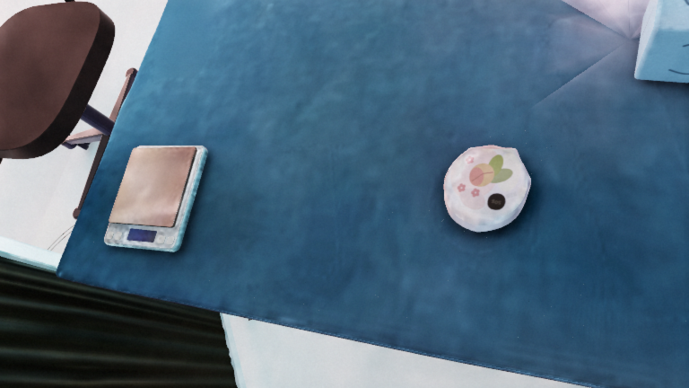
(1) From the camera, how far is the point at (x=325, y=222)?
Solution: About 451 mm.
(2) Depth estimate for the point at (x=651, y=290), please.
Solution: About 341 mm.
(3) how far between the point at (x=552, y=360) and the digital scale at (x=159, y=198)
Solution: About 418 mm.
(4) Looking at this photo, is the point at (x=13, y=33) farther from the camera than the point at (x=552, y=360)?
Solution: Yes.
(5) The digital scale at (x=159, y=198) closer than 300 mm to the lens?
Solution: No.
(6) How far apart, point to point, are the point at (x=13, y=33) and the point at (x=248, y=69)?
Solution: About 1201 mm.
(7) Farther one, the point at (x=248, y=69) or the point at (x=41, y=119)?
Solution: The point at (x=41, y=119).
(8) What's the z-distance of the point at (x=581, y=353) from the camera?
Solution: About 341 mm.
